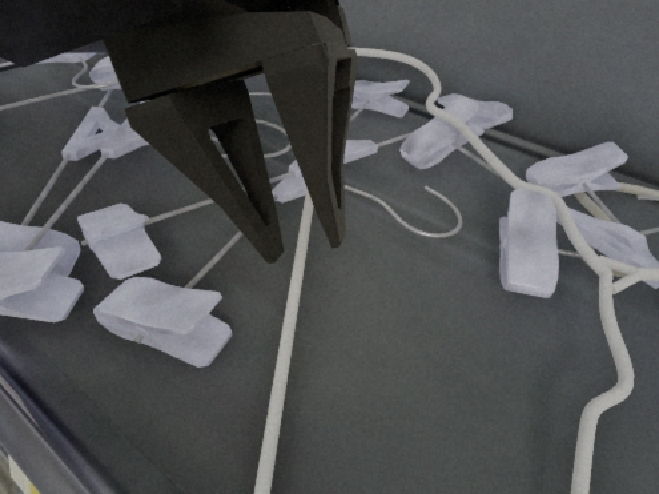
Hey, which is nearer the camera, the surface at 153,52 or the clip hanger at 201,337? surface at 153,52
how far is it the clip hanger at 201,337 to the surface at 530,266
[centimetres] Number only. 13.8
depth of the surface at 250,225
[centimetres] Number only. 19.0
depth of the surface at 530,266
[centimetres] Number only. 20.4
